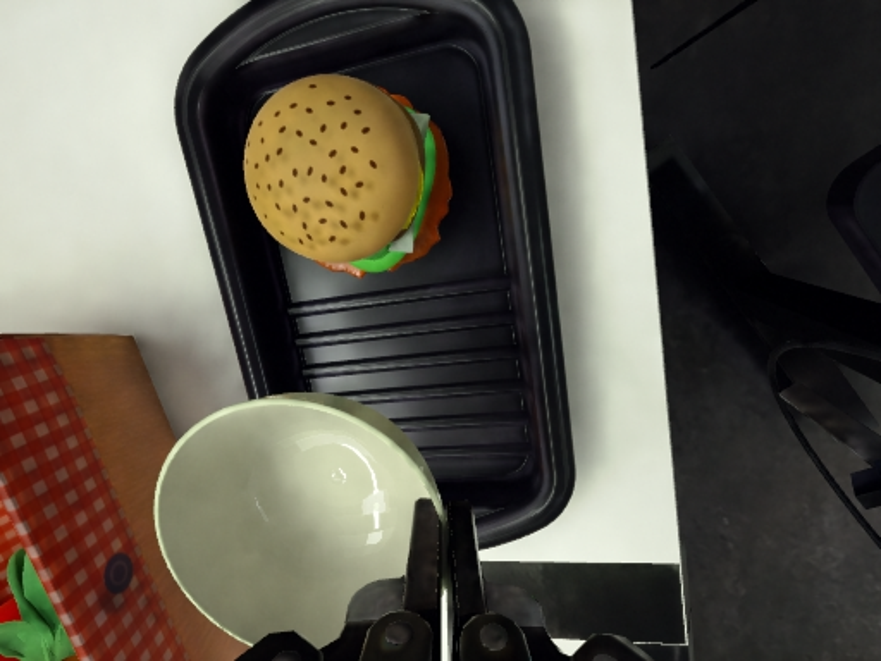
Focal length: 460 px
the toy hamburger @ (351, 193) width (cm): 8
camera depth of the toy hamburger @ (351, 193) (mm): 152
